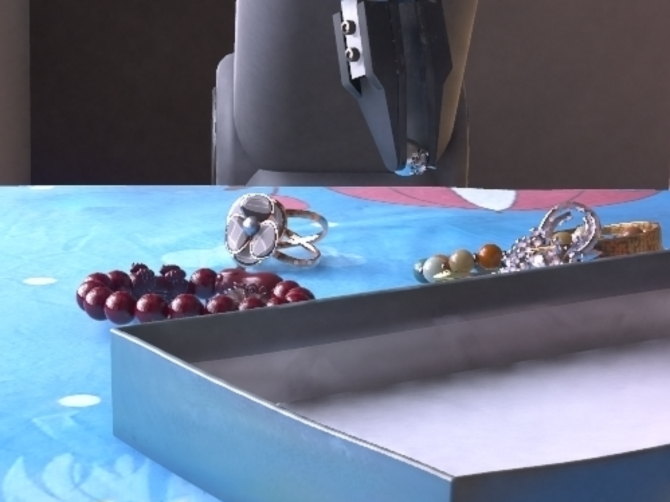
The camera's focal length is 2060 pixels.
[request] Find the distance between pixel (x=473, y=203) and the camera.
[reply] 1024 millimeters.
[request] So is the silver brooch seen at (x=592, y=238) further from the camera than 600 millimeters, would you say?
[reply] Yep.
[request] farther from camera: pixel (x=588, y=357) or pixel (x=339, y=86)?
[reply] Pixel (x=339, y=86).
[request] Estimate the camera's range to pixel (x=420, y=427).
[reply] 638 millimeters.
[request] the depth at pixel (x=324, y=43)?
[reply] 1432 millimeters.
